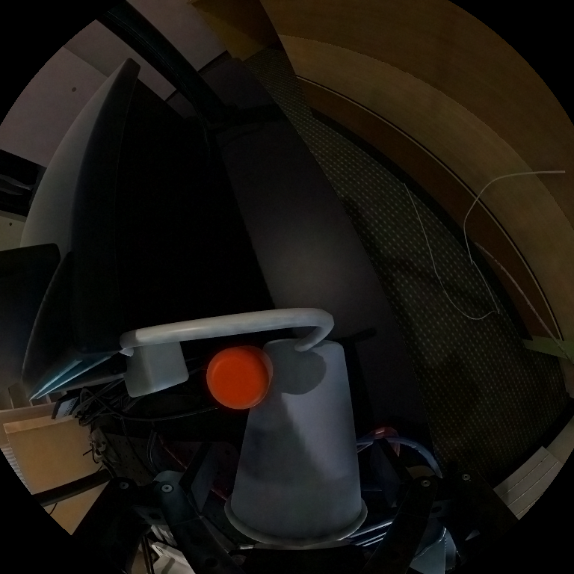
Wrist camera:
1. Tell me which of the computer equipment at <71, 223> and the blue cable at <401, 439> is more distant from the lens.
the blue cable
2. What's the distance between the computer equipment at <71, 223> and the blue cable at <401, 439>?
8.9 in
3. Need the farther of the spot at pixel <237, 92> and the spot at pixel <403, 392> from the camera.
the spot at pixel <237, 92>
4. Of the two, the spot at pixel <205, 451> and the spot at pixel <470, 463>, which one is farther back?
the spot at pixel <470, 463>
